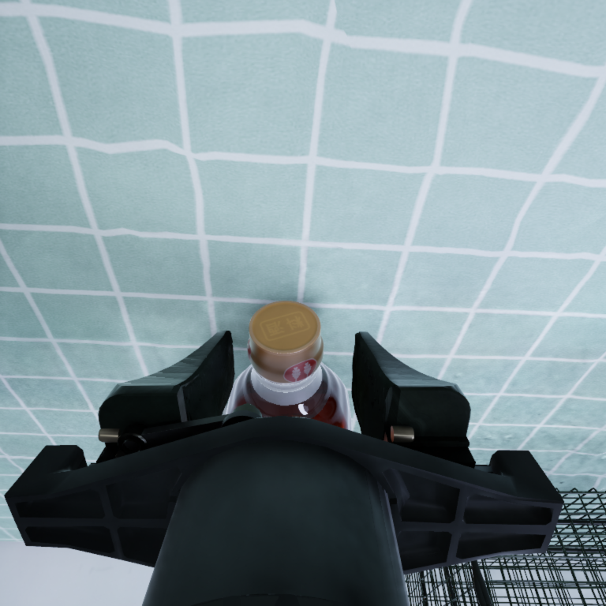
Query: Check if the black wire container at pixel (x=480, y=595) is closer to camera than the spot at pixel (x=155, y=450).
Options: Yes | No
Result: No
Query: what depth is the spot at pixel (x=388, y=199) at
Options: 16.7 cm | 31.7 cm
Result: 16.7 cm
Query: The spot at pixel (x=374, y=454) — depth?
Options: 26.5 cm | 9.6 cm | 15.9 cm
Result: 9.6 cm
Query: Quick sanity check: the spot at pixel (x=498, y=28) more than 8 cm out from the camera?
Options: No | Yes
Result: Yes
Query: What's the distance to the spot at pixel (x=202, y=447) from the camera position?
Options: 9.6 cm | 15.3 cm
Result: 9.6 cm
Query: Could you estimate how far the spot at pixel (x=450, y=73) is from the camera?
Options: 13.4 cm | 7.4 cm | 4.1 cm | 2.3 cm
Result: 13.4 cm
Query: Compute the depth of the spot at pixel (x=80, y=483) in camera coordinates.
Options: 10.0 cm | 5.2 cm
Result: 10.0 cm
